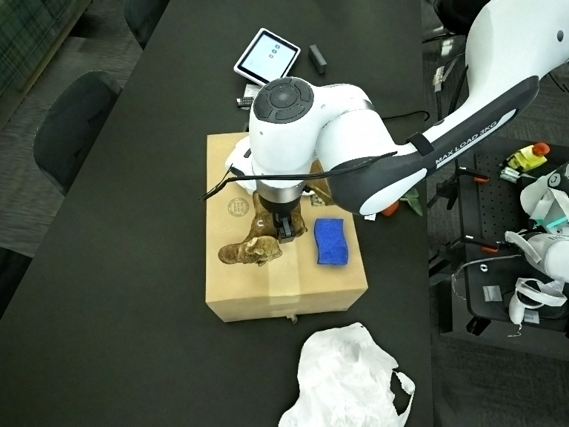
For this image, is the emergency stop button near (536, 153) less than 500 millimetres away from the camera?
No.
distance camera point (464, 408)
1490 millimetres.
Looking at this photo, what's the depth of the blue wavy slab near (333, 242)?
750 millimetres.
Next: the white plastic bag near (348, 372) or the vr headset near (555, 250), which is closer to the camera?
The vr headset.
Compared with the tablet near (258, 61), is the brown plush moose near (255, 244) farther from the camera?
No.
